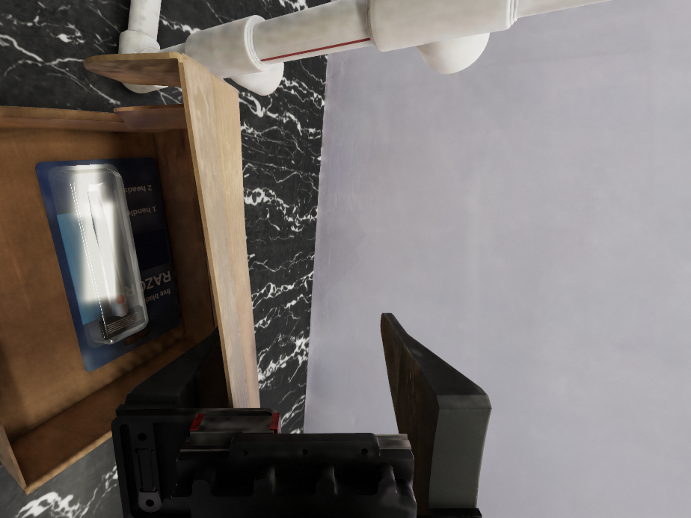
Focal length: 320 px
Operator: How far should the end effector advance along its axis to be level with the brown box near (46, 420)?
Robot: 0.06 metres
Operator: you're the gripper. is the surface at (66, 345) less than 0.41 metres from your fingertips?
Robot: yes
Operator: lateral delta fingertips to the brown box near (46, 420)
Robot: left by 0.24 metres
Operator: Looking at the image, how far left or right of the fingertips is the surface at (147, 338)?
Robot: left by 0.18 metres
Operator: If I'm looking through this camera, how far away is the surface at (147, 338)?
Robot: 0.36 metres
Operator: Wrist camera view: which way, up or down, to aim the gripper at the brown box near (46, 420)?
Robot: down
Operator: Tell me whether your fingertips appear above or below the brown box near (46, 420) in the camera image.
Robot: above
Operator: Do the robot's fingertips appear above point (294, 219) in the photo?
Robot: no
